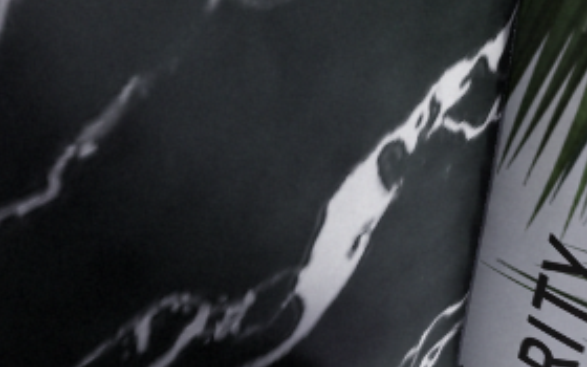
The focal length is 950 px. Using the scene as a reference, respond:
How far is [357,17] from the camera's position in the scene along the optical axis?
0.368 feet

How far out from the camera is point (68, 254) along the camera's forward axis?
0.310 ft

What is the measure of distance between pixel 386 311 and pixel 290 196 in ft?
0.142

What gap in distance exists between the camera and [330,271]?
0.134 metres

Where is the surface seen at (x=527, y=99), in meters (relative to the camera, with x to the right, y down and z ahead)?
(0.035, -0.013, 0.142)

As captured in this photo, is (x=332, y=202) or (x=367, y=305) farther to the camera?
(x=367, y=305)

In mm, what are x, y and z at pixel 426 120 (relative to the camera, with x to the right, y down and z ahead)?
(19, -9, 135)

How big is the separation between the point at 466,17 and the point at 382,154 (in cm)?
2.2

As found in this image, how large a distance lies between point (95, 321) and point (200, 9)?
3.4 centimetres

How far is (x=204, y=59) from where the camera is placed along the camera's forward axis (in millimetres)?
97

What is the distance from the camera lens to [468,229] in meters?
0.164

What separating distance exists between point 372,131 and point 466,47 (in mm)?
21

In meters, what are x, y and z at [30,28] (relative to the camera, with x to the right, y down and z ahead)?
(-0.021, -0.012, 0.080)

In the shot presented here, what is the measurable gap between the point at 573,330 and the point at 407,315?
0.028 m

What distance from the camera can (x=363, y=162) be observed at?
0.128m

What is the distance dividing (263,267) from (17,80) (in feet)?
0.154

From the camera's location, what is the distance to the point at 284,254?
12.3 cm

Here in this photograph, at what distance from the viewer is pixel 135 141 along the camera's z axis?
95 millimetres

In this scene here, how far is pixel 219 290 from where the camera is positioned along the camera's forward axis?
116 mm
